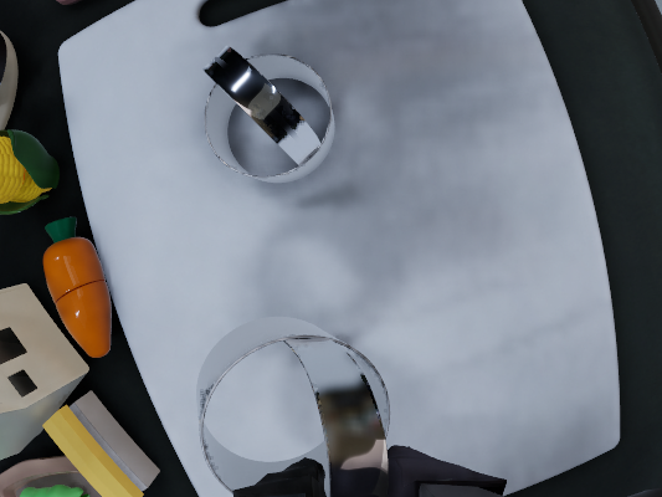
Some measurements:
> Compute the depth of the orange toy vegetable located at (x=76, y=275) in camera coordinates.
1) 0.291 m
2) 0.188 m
2)
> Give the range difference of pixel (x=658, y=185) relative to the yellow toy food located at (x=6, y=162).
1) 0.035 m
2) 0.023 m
1)
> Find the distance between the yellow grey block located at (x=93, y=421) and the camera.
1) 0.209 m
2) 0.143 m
1)
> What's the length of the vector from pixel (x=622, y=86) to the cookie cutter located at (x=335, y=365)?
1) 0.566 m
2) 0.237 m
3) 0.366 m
2)
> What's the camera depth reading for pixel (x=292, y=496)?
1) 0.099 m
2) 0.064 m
2)
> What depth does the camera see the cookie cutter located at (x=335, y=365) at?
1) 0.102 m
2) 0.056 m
1)
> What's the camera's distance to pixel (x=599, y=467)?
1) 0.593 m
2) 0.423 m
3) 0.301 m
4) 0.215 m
4)
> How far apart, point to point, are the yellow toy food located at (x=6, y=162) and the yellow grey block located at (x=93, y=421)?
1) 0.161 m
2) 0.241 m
1)
